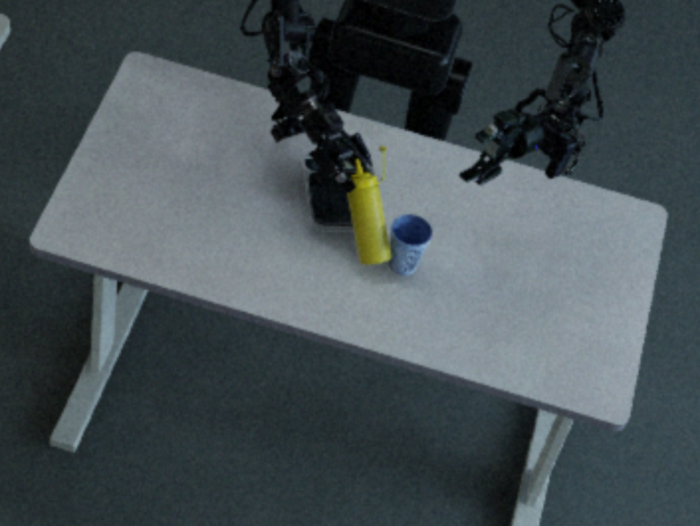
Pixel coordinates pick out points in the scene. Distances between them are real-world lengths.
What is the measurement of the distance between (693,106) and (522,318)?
1819 mm

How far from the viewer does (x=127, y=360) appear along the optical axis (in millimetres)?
3961

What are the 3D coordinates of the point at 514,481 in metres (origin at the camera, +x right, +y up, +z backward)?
(0.390, -0.516, -3.902)

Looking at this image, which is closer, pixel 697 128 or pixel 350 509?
pixel 350 509

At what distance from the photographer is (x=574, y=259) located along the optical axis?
3.372 meters

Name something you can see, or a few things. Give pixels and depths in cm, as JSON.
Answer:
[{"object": "yellow squeeze bottle", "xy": [373, 233], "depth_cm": 320.2}]

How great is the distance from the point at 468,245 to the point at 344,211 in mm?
265

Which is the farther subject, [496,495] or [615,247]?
[496,495]

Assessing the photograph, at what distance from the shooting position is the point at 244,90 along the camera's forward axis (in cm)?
354.5

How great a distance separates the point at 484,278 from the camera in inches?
129.99

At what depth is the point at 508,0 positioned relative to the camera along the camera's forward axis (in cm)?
503.0

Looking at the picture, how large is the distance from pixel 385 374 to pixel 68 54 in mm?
1338

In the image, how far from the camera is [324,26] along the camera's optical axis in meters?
3.665

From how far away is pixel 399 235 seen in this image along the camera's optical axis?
326.9 cm

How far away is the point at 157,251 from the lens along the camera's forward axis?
3222 millimetres

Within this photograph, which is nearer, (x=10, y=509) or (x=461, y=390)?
(x=10, y=509)

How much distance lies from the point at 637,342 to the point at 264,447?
1.013 meters

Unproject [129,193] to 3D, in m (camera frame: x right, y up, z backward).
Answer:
(-0.441, 0.139, -3.308)
